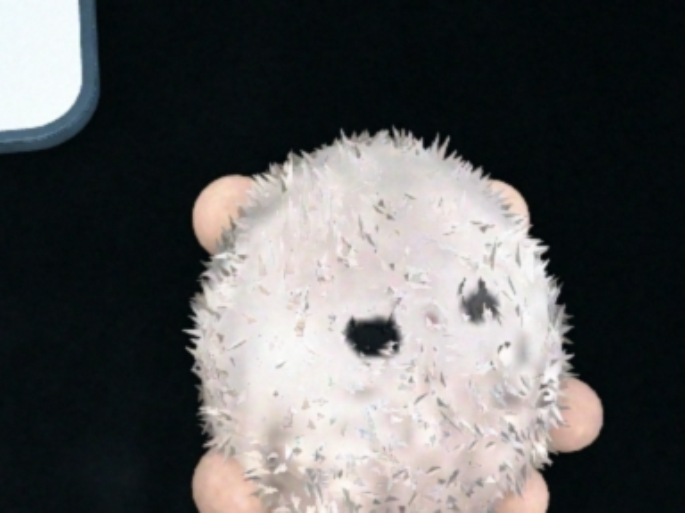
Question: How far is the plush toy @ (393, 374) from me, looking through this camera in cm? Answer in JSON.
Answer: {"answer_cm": 13.4}

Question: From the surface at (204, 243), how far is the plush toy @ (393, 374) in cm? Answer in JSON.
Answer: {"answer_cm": 4.6}

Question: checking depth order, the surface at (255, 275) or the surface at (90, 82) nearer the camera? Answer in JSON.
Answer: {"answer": "surface at (255, 275)"}

